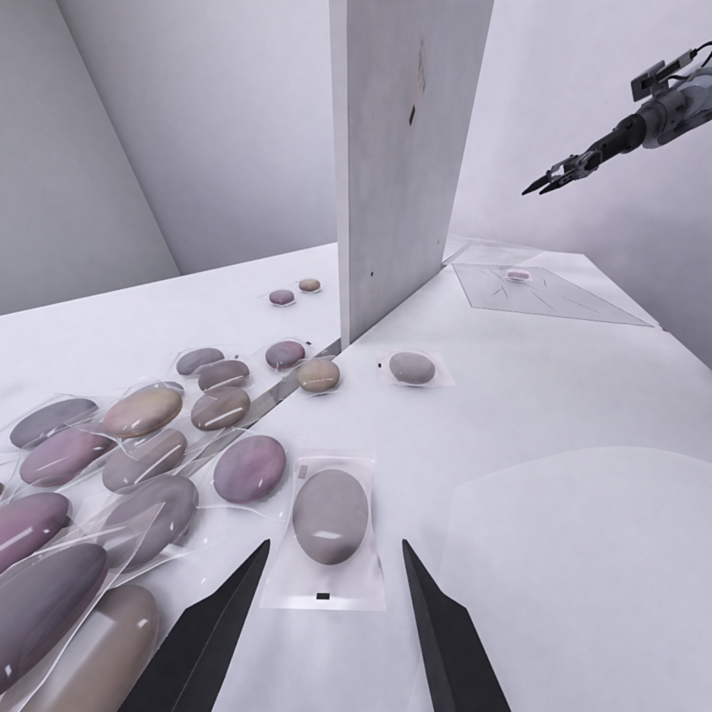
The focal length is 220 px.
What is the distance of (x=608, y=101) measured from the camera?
26.64 inches

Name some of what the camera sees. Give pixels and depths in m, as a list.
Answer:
- clear plastic wrap sheet [479, 289]: 0.498 m
- yellowish wrapped disc [151, 418]: 0.153 m
- grey packaged disc [322, 578]: 0.108 m
- dark wrapped disc [78, 579]: 0.090 m

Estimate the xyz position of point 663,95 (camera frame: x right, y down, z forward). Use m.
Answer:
(0.617, -0.522, 0.440)

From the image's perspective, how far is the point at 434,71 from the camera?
0.881 feet

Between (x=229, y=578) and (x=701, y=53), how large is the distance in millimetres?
1382

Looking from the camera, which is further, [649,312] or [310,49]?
[310,49]

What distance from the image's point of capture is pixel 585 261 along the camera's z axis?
76.2cm

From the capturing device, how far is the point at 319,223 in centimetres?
138.9

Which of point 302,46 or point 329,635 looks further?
point 302,46

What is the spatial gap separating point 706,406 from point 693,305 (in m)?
1.057

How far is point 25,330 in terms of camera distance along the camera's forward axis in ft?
1.040

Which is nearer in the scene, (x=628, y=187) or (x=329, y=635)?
(x=329, y=635)

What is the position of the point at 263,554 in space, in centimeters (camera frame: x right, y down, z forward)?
(-3.9, 8.5, 9.4)

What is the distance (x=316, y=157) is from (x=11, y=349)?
1.435 metres

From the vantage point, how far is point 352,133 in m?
0.186

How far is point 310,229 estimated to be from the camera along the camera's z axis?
56.82 inches

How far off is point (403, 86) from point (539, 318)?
37.7 centimetres

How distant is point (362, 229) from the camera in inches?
9.58
